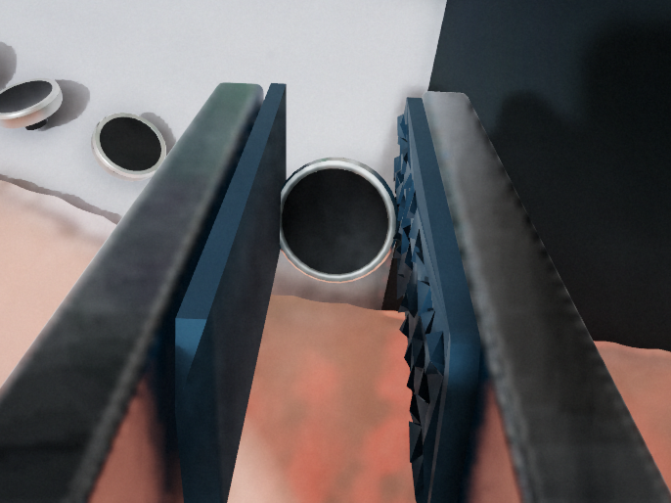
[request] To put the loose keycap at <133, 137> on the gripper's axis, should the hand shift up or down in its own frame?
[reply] Down.
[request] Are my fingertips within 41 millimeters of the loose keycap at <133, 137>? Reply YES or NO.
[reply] NO.
